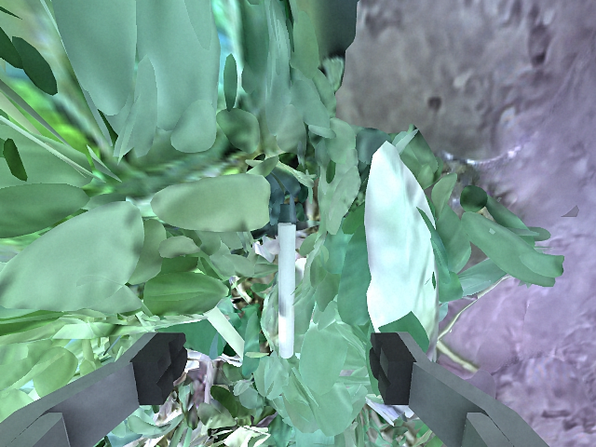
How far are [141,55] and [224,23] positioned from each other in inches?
2.17

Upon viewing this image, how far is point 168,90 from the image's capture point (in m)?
0.081

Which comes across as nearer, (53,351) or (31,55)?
(31,55)

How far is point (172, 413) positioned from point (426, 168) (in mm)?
363

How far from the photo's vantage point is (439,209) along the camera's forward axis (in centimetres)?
18.5

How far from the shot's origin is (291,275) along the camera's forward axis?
0.592ft

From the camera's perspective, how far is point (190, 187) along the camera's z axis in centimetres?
8.6

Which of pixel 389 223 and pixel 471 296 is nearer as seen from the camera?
pixel 389 223

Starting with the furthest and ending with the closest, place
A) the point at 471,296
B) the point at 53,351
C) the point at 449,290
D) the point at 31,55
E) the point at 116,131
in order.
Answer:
1. the point at 471,296
2. the point at 449,290
3. the point at 53,351
4. the point at 116,131
5. the point at 31,55

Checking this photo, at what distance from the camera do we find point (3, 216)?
2.91 inches

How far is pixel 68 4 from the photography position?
6.0 centimetres

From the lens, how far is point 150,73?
0.076m

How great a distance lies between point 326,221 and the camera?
0.570ft

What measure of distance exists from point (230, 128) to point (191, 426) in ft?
0.984

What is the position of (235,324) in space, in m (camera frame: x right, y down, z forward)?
(-0.061, 0.098, 0.205)

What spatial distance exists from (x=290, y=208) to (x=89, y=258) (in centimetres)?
12.3

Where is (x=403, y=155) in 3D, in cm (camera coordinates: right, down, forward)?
(8.8, -5.7, 17.6)

